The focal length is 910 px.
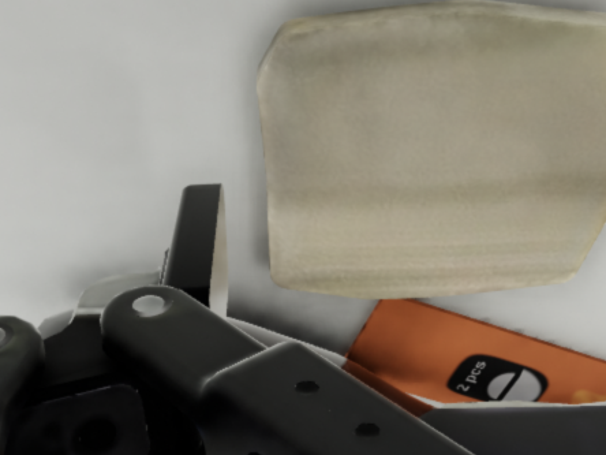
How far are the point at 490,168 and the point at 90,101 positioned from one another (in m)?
0.078

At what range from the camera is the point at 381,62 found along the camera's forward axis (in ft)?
0.534

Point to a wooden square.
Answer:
(389, 109)

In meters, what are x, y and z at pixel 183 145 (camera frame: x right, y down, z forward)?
(-0.023, -0.016, 0.180)

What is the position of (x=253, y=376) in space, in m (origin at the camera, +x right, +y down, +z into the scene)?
(-0.005, 0.015, 0.095)

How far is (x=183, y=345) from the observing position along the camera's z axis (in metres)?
0.107

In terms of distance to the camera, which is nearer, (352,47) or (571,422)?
(571,422)

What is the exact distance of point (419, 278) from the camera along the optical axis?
0.192 m

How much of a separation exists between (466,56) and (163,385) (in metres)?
0.087

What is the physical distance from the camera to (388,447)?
0.281 feet

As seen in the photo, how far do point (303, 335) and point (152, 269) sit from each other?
0.126 feet

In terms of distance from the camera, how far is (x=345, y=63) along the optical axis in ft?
0.534

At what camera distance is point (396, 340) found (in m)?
0.207

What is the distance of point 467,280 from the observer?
0.193 metres

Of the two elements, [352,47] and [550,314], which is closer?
[352,47]

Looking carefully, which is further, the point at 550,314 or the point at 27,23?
the point at 550,314

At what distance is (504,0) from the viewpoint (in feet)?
0.538

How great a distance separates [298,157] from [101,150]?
0.128 feet
